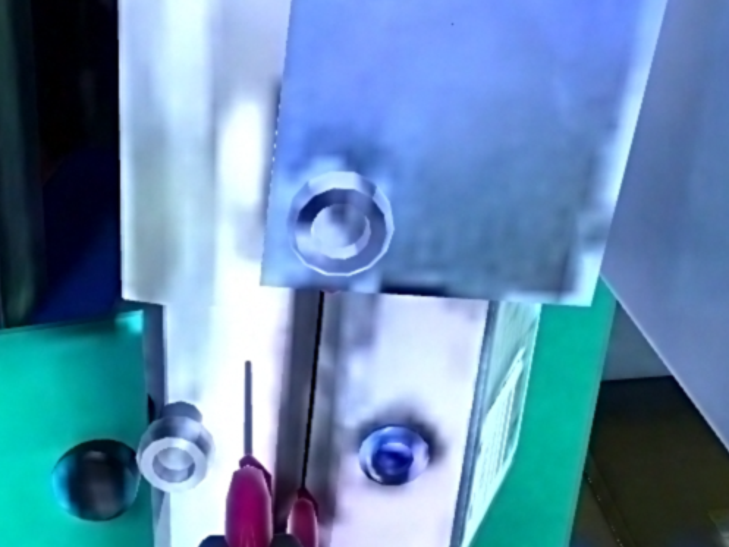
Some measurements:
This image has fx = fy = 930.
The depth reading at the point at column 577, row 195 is 0.098 m.
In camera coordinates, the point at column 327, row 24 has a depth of 0.089 m.
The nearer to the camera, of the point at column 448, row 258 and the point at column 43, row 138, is the point at column 448, row 258.
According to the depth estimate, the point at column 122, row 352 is 0.147 m from the camera.
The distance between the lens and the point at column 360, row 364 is 0.162 m.
